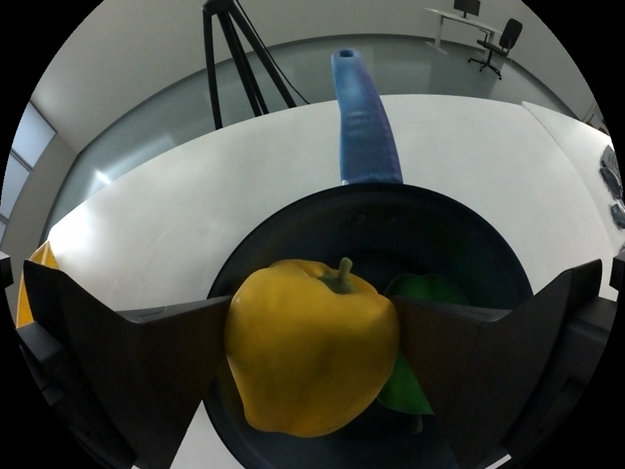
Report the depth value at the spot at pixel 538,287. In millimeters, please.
133 millimeters

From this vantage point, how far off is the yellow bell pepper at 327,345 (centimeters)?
6.4 centimeters

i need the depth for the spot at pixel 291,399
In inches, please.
2.6 inches

